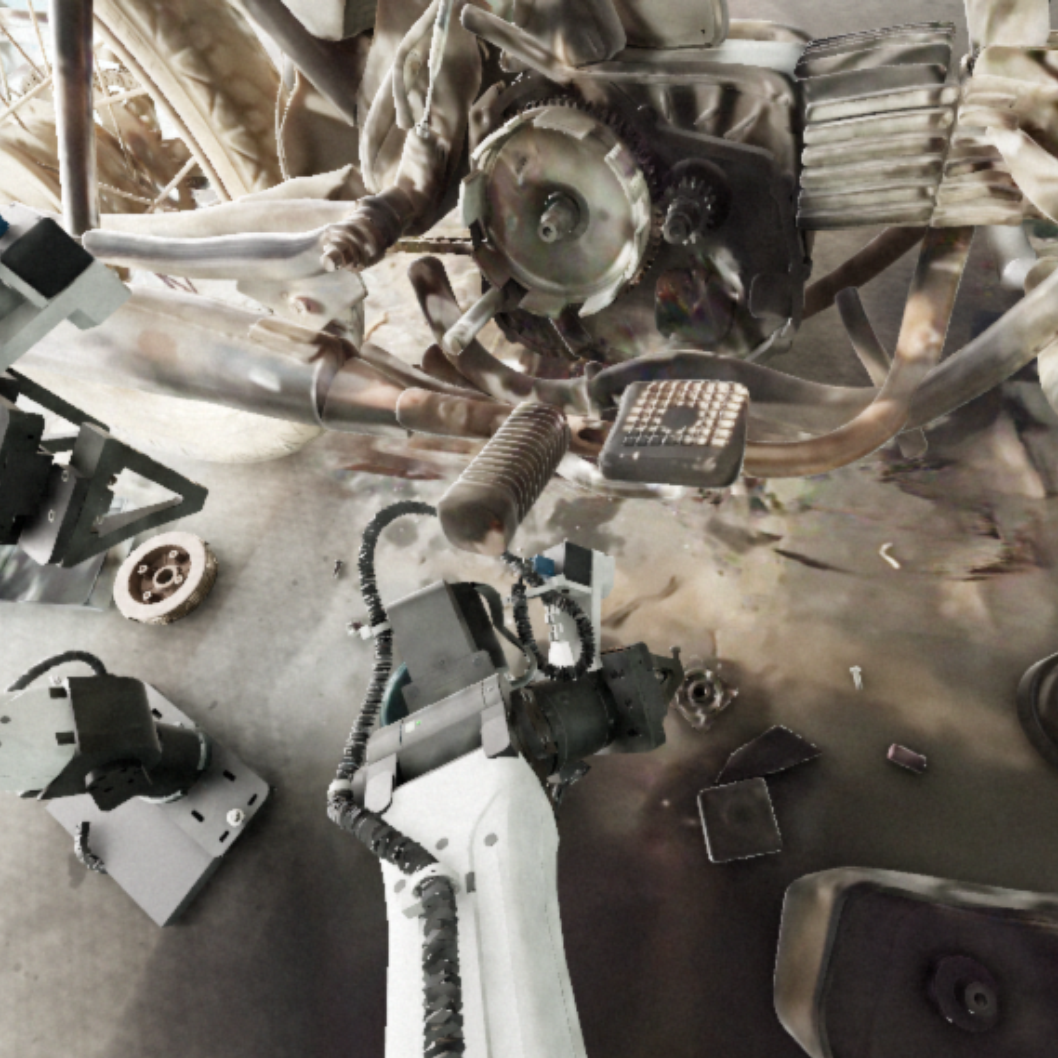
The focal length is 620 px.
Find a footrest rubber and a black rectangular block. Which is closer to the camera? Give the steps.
Footrest rubber: at (497, 515), depth ≈ 29.8 cm
Black rectangular block: at (727, 837), depth ≈ 48.6 cm
Depths: 29.8 < 48.6
Closer to the camera: footrest rubber
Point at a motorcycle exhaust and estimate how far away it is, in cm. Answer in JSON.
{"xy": [186, 326], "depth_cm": 41.4}
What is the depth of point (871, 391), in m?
0.393
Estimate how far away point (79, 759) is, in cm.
44.5
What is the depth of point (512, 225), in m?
0.394
